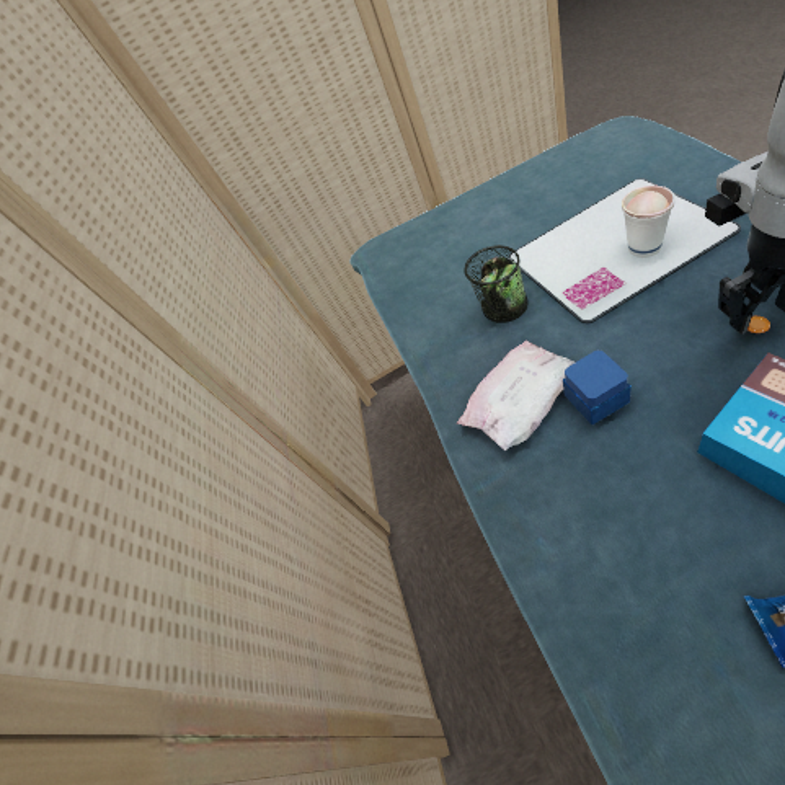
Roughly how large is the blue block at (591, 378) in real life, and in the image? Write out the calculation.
Real span ~ 8.2 cm
Endpoints: (580, 359), (612, 412)
Span in pixels = sqrt((612 - 580)**2 + (412 - 359)**2) = 62 px
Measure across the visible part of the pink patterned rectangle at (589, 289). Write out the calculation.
Real span ~ 8.6 cm
Endpoints: (570, 301), (614, 275)
Span in pixels = sqrt((614 - 570)**2 + (301 - 275)**2) = 51 px
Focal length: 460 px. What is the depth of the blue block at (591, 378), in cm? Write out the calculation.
Depth = focal length * real span / span in pixels = 460 * 8.2 / 62 = 60.8 cm
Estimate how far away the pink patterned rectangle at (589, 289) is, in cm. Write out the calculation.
Depth = focal length * real span / span in pixels = 460 * 8.6 / 51 = 77.6 cm
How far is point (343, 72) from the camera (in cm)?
102.4
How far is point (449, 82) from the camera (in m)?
1.156
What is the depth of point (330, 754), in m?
0.595
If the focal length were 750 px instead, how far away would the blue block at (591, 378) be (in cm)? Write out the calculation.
Depth = focal length * real span / span in pixels = 750 * 8.2 / 62 = 99.2 cm
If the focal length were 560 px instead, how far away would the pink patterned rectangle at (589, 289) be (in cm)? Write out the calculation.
Depth = focal length * real span / span in pixels = 560 * 8.6 / 51 = 94.4 cm
